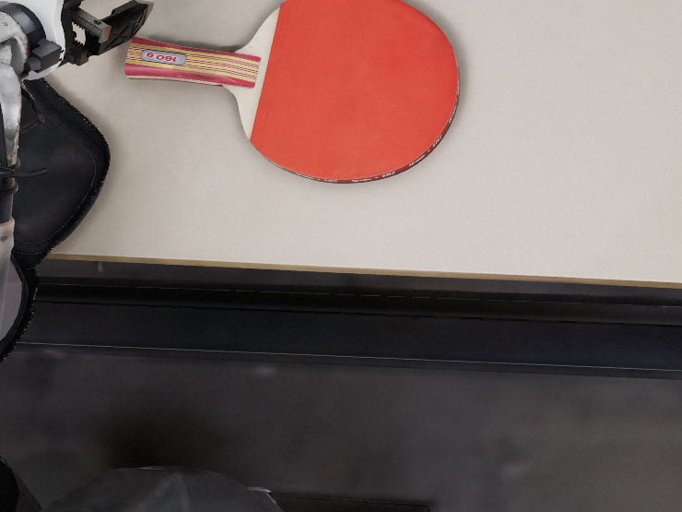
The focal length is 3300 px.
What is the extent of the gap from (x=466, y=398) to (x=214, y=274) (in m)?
0.29

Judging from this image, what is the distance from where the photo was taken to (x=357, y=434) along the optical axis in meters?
3.21

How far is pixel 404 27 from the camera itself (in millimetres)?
2449

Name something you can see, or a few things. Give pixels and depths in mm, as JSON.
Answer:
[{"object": "red table tennis paddle", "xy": [318, 69], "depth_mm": 2455}]

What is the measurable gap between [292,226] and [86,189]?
16.5 centimetres

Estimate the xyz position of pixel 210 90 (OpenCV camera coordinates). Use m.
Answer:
(-0.098, -0.125, 2.488)

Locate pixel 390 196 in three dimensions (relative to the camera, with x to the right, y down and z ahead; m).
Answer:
(0.036, -0.044, 2.429)

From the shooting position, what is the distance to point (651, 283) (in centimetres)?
236.9

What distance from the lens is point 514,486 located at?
10.344ft

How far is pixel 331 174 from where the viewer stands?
2.43 metres

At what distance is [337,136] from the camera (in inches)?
95.93

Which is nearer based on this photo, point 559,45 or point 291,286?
point 559,45

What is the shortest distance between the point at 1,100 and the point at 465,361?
98.2cm

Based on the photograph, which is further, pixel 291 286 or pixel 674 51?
pixel 291 286

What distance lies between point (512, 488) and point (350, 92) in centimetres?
80.3

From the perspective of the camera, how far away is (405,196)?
242.6 centimetres

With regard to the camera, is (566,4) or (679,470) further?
(679,470)

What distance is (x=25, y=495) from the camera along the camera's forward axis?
9.726 ft
